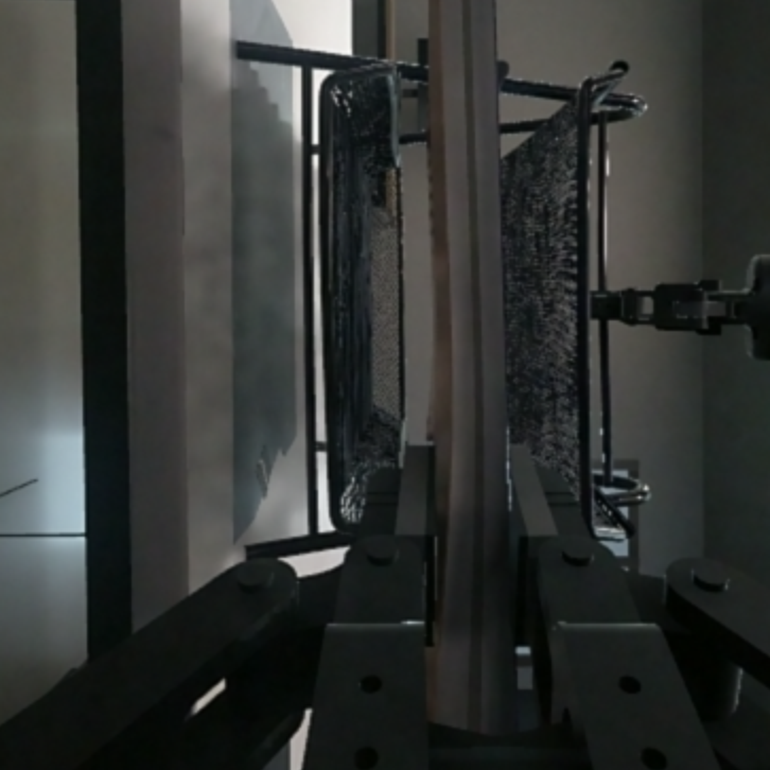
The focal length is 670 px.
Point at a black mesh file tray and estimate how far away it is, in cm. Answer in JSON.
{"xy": [344, 172], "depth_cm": 41.5}
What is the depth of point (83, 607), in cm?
169.3
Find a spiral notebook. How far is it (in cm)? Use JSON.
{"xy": [476, 315], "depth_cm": 12.0}
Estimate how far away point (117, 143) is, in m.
0.322
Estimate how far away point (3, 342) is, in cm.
136.4
